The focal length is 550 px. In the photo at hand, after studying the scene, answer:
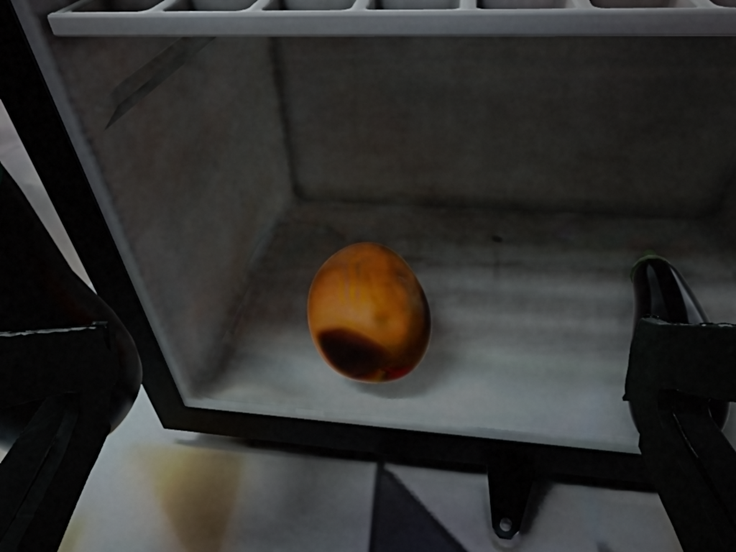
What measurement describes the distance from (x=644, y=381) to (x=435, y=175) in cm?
37.8

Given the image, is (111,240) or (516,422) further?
(516,422)

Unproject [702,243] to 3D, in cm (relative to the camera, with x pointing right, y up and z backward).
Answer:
(25.3, 2.5, -41.7)

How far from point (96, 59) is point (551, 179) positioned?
1.105ft

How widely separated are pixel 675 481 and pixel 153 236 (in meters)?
0.25

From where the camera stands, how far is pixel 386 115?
42.5 cm

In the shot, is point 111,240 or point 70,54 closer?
point 70,54

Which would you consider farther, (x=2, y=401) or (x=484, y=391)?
(x=484, y=391)

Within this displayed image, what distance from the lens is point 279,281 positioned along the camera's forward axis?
406 mm

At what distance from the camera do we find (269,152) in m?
0.42

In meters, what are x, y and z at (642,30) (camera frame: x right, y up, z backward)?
(0.083, 0.074, -0.166)

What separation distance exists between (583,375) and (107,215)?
0.27m

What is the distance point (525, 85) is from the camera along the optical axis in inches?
15.51

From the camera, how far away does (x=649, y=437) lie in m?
0.09

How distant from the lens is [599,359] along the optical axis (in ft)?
1.11

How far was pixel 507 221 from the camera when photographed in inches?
17.68

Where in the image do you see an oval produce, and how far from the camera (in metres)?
(368, 297), 0.299 metres

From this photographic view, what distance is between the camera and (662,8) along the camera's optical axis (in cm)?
16.3
